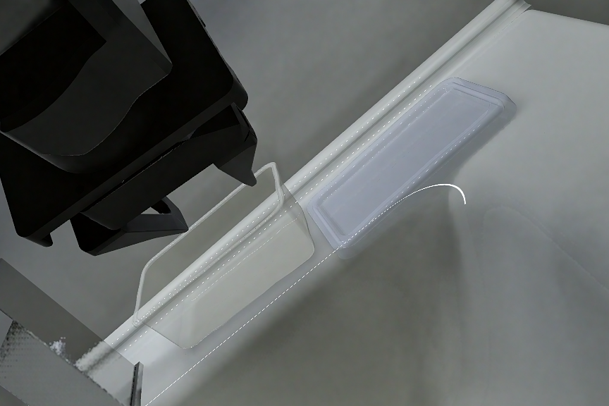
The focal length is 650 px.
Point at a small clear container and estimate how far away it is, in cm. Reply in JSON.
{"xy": [201, 267], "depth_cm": 49.7}
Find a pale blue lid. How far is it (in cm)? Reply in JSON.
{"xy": [473, 110], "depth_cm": 39.9}
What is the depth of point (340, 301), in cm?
41.2
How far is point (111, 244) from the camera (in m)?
0.273
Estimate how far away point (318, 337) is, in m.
0.418
